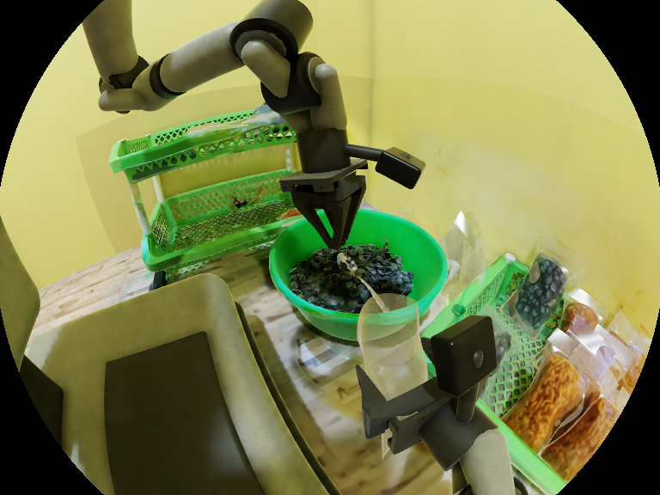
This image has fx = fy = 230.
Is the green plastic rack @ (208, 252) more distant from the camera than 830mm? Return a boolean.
false
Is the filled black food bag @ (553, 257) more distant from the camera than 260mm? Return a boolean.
true
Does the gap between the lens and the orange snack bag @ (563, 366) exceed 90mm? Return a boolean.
true
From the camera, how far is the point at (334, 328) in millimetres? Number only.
364
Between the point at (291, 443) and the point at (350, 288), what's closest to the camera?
point at (291, 443)
